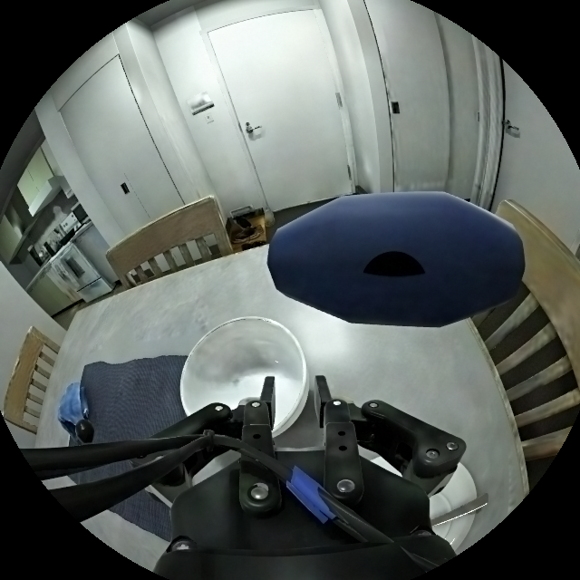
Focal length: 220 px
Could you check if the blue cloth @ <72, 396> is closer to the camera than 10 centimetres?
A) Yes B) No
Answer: B)
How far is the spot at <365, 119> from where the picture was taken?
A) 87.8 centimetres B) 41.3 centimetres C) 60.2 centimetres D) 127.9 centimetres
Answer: D)
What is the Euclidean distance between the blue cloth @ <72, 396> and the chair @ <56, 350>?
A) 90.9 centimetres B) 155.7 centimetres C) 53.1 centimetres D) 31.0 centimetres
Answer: C)
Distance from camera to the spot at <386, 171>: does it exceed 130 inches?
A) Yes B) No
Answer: B)
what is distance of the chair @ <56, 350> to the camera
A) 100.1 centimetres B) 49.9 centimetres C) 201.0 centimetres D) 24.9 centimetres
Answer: B)
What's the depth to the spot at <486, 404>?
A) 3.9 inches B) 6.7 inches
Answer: B)
